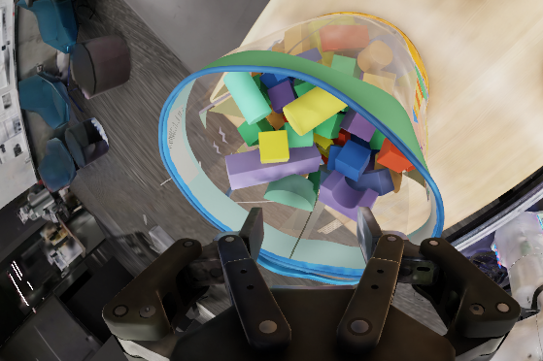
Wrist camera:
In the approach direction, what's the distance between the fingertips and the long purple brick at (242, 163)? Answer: 19.5 cm.
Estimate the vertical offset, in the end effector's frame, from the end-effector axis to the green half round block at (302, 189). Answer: Down 5.9 cm.
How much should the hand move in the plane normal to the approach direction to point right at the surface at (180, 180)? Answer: Left 16.9 cm, then down 3.2 cm.
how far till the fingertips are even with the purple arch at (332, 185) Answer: 19.2 cm.
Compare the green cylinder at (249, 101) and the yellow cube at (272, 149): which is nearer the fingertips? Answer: The yellow cube.
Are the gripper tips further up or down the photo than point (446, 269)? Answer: Up.
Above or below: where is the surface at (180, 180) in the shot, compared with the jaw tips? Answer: Above.
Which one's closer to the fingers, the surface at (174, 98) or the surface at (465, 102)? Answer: The surface at (174, 98).
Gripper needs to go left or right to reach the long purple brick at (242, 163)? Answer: Left.
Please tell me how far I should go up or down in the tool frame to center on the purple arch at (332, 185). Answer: Down 4.8 cm.
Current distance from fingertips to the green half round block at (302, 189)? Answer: 21.6 cm.
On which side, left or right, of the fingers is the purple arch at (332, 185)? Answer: Right.
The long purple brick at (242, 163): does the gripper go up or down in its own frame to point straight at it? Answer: Down.
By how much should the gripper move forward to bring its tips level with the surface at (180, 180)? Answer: 16.1 cm.
